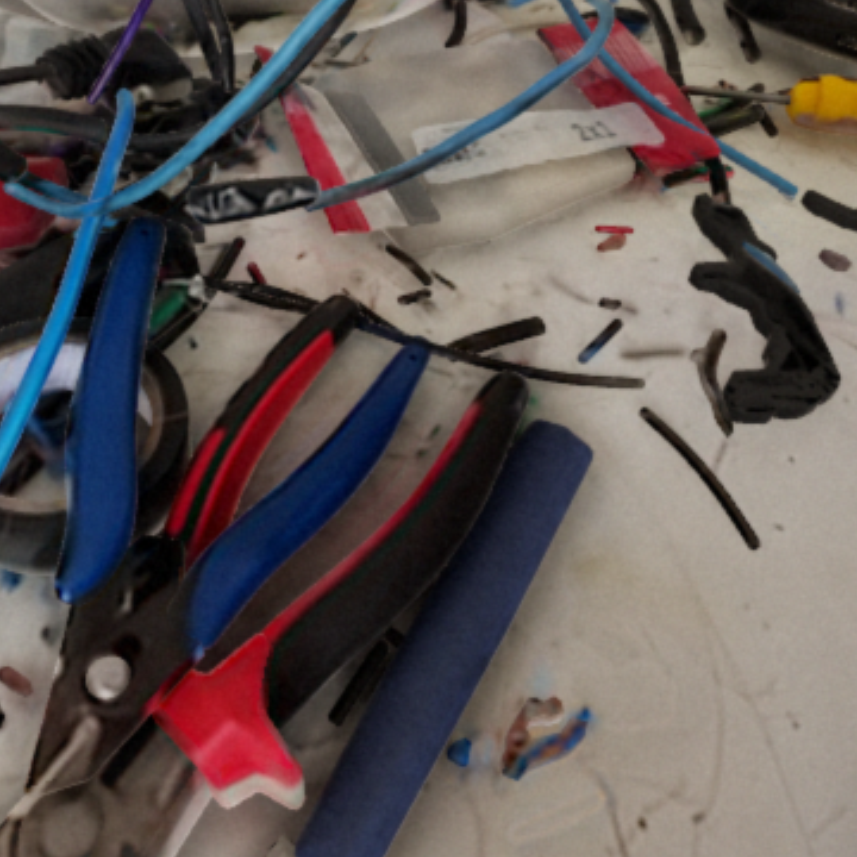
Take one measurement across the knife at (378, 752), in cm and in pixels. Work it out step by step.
Physical span ≈ 1.5 cm
Opposite edges: (351, 735), (425, 781)
Span in pixels = √((425 - 351)² + (781 - 735)²) = 87 px
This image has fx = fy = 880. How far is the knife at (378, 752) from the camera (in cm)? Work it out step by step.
Distance = focal length · physical span / span in pixels = 880 · 1.5 / 87 = 15.2 cm
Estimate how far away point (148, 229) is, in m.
0.203
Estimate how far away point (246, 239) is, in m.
0.249
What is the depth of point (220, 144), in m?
0.270
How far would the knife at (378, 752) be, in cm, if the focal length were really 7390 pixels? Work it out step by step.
Distance = focal length · physical span / span in pixels = 7390 · 1.5 / 87 = 127.4 cm
